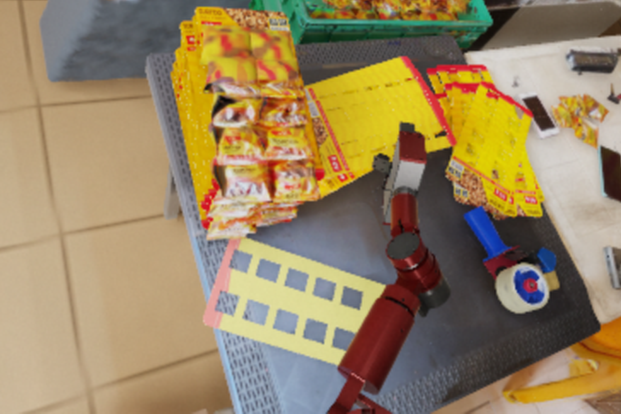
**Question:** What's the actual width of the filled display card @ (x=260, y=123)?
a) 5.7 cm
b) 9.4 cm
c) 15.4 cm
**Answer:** c

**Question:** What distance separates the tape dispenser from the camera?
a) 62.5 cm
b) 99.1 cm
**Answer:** b

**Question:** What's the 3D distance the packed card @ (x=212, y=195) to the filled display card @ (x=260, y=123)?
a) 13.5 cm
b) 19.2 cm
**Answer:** a

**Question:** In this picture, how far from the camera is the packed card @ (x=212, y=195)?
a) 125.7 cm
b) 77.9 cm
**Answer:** b

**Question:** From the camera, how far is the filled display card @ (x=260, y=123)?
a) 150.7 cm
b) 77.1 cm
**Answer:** b

